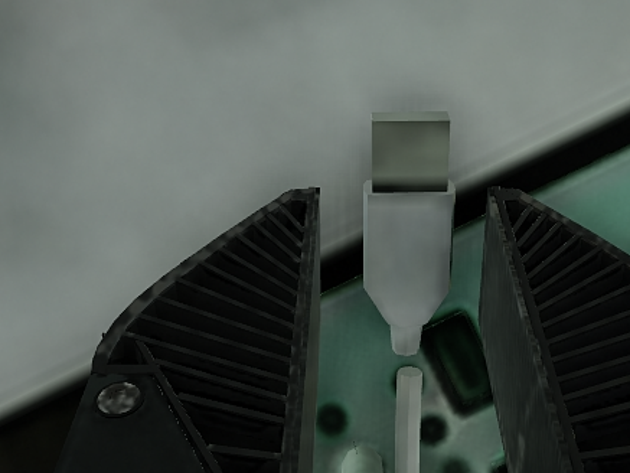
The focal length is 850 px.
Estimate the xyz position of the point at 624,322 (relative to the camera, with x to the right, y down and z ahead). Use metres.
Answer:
(0.038, 0.011, 0.103)

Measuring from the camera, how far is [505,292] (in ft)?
0.381

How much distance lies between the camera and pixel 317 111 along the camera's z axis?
0.149 metres

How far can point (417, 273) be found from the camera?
0.140 meters

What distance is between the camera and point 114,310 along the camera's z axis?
154 millimetres

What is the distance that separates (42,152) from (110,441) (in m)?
0.077

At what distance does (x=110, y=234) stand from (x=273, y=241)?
4.6cm

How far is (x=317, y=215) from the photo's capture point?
0.408 feet

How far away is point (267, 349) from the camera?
10.3cm

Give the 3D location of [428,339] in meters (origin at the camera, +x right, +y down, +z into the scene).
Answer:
(0.021, 0.019, 0.154)

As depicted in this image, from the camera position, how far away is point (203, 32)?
0.148m

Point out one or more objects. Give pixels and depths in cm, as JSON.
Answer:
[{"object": "usb plug", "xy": [405, 258], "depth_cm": 13.9}, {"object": "white cable", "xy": [405, 470], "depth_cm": 14.6}]

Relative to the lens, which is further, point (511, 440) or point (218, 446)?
point (511, 440)

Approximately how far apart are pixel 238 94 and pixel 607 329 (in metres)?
0.077

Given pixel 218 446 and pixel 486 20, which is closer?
pixel 218 446

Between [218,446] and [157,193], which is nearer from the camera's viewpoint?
[218,446]

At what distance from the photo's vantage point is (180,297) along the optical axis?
112 millimetres

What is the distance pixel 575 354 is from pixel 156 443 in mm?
48
